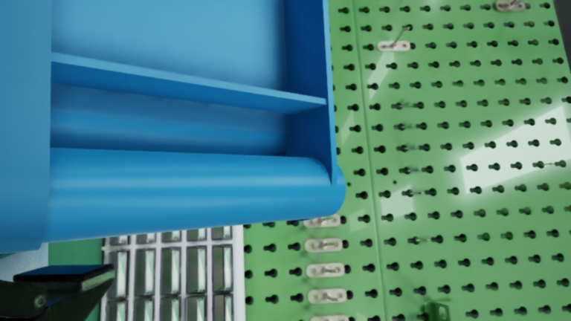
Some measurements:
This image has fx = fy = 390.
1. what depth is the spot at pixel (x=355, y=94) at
89.0cm
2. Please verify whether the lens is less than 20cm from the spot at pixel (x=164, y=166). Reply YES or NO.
YES
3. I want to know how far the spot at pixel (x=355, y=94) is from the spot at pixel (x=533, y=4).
51.7cm
